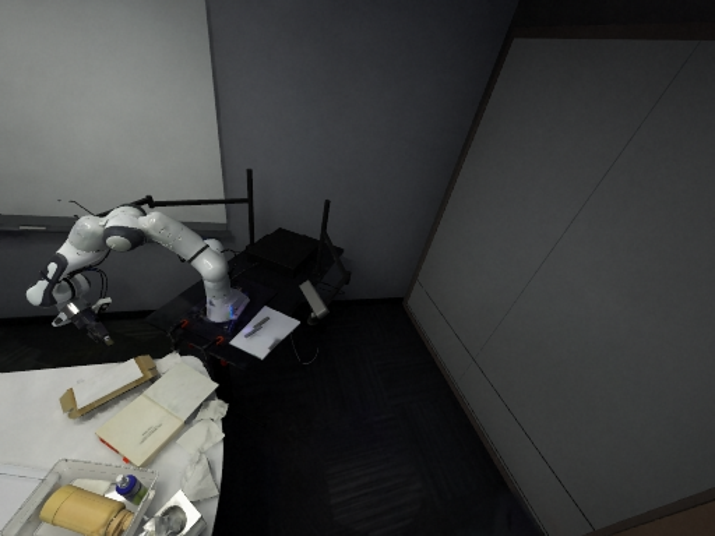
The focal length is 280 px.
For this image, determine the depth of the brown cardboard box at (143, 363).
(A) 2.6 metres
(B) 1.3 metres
(B)
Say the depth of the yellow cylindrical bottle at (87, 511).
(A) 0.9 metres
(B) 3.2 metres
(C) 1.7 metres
(A)
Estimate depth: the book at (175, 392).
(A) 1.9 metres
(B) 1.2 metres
(B)
